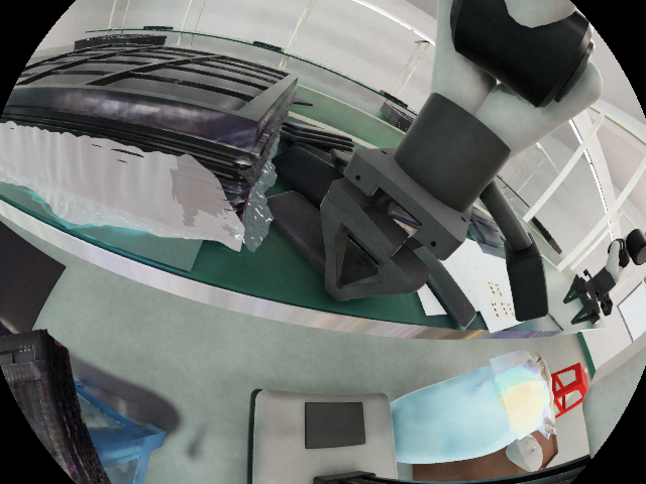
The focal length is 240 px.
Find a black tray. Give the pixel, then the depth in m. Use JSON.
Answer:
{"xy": [104, 103], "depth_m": 0.083}

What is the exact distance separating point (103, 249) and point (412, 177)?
198 mm

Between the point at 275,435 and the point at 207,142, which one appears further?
the point at 275,435

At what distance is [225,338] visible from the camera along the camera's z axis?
2.642 feet

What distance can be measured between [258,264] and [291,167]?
127 millimetres

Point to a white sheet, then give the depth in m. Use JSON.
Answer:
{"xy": [472, 271], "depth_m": 0.297}

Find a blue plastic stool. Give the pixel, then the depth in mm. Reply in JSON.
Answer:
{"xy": [144, 442], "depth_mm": 337}

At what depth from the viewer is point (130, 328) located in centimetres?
64.0

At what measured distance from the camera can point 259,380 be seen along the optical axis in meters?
0.749

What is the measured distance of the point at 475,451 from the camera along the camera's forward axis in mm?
349

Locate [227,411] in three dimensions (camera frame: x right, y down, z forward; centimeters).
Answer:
(-32.4, 57.7, 62.0)

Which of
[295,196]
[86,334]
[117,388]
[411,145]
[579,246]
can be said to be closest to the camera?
[411,145]

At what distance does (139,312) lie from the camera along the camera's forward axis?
69.8cm

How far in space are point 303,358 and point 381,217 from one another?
0.911 m

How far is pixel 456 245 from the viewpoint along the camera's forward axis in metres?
0.090

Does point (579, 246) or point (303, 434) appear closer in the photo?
point (303, 434)

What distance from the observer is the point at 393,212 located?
0.892 feet

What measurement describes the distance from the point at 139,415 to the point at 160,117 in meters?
0.889

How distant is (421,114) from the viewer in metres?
0.107

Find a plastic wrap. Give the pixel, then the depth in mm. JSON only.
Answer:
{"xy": [140, 190], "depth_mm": 123}

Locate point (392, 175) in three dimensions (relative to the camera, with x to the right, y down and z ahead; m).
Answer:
(0.031, -0.030, 0.102)
